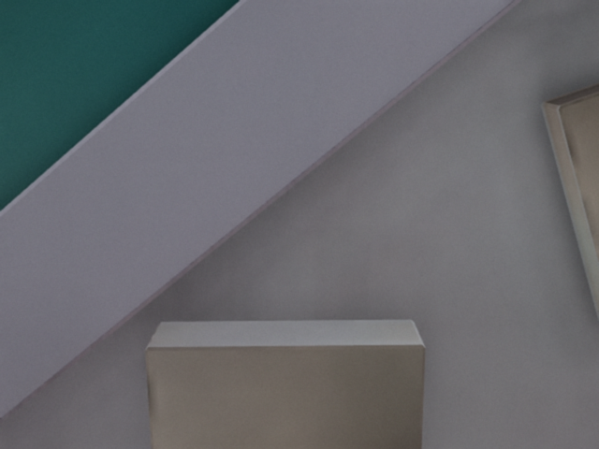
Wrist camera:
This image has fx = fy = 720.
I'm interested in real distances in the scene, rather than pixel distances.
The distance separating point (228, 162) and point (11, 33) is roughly 0.035 m.
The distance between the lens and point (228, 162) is 0.083 m.
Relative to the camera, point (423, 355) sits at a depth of 0.096 m.
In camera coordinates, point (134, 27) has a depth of 0.092 m.
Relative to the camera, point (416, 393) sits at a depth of 0.098 m.
